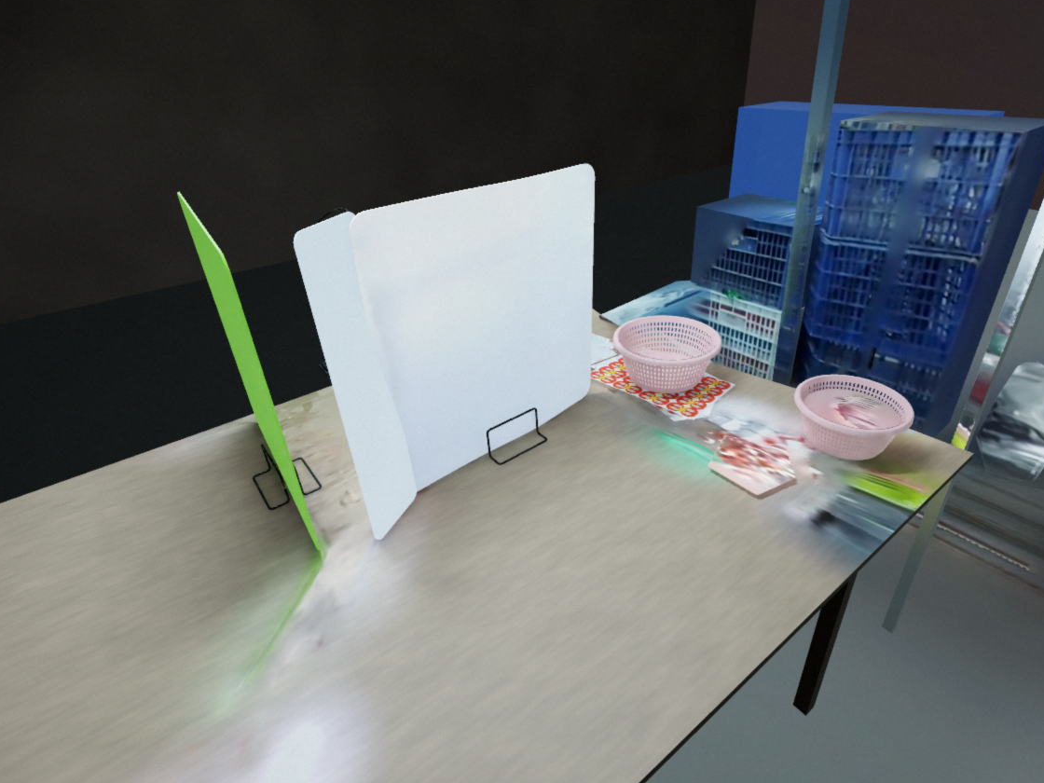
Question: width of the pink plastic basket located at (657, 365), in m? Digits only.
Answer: 0.26

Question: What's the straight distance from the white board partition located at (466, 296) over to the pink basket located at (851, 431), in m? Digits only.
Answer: 0.89

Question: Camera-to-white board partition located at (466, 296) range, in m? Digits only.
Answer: 1.19

